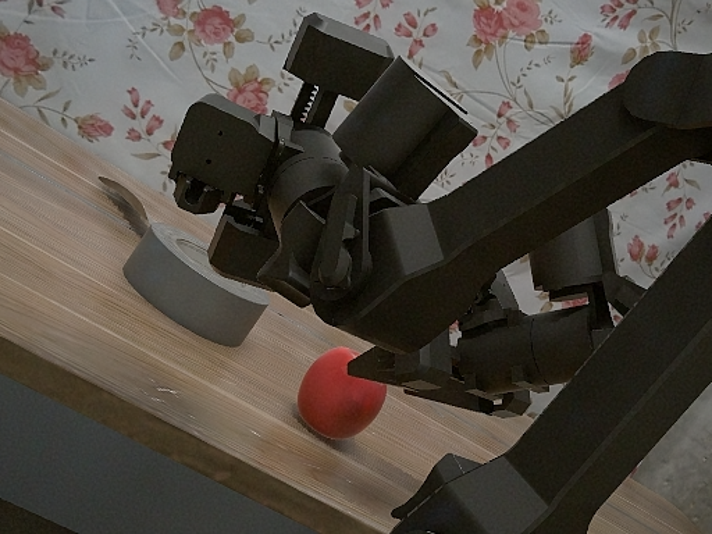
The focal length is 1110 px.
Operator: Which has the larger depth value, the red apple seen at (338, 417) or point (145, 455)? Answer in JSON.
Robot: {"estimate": "point (145, 455)"}
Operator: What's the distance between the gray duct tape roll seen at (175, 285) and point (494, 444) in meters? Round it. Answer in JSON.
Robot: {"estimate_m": 0.6}
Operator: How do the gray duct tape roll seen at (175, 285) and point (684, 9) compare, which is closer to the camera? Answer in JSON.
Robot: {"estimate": "gray duct tape roll seen at (175, 285)"}
